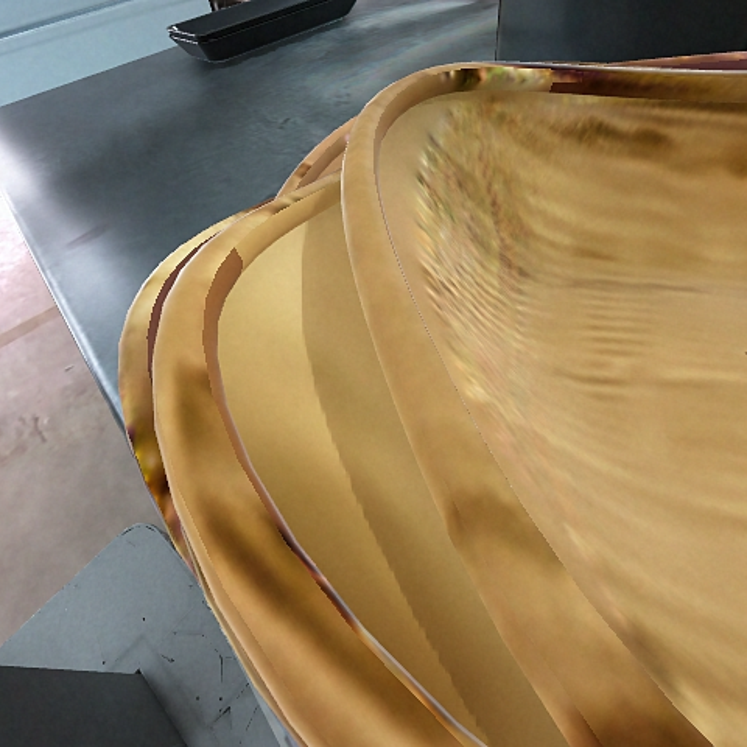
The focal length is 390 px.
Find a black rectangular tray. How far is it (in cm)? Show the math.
Location: (308, 16)
Opposite edges: (185, 50), (347, 15)
Apparent span = sqrt((347 - 185)^2 + (50 - 15)^2) = 166 px
Physical span: about 19.0 cm
Depth = focal length * physical span / apparent span = 390 * 19.0 / 166 = 44.6 cm
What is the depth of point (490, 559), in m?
0.029
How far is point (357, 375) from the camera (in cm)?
6.3
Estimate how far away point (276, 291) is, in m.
0.062
